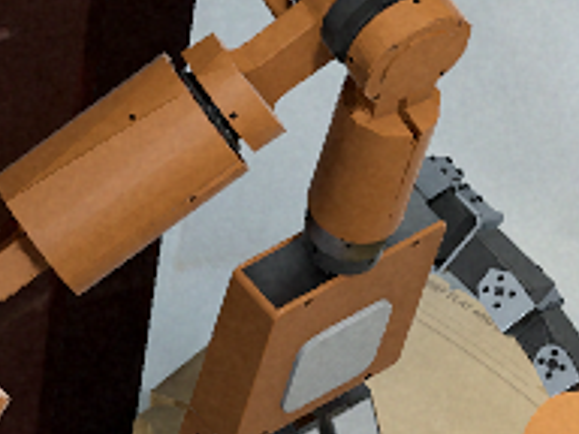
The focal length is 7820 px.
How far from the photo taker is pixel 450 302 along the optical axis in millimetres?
4506

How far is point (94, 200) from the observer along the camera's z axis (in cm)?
383.9

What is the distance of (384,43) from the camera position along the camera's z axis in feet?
12.54

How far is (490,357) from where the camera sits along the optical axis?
448.1 centimetres

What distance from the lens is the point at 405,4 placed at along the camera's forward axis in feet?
12.55

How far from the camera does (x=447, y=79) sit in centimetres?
443.6

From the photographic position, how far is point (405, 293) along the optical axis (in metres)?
4.03

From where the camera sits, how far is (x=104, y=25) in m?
4.59
